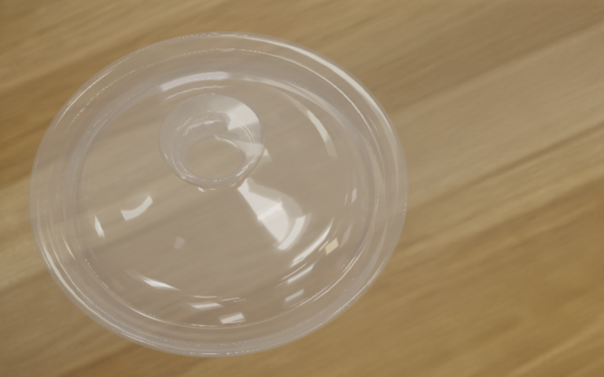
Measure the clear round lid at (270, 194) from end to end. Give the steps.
Actual size ~ 9.3 cm
Edges: (28, 194), (408, 194)
Size in the image = 408 - 28 = 380 px
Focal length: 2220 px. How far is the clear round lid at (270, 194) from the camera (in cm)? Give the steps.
Distance = focal length * actual size / size in the image = 2220 * 9.3 / 380 = 54.3 cm
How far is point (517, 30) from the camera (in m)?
0.58
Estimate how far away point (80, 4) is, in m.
0.59
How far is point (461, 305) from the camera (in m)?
0.54
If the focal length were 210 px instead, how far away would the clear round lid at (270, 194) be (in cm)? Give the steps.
Distance = focal length * actual size / size in the image = 210 * 9.3 / 380 = 5.1 cm
